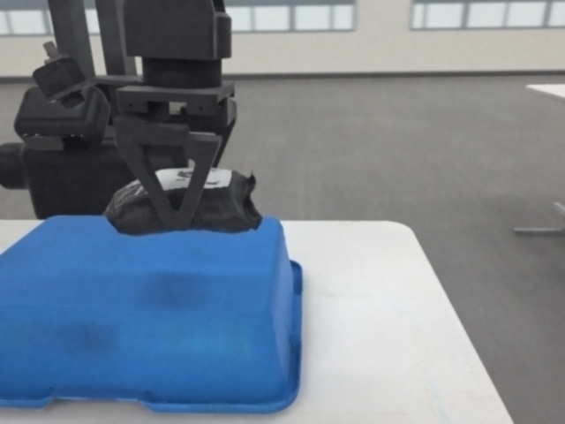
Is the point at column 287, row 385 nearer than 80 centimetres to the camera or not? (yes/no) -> Yes
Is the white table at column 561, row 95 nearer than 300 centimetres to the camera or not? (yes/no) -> Yes
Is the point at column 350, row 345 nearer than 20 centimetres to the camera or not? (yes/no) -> No
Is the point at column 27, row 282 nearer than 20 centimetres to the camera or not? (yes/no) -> No
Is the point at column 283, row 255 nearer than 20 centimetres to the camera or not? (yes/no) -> No
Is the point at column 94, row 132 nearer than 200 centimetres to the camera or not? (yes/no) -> Yes
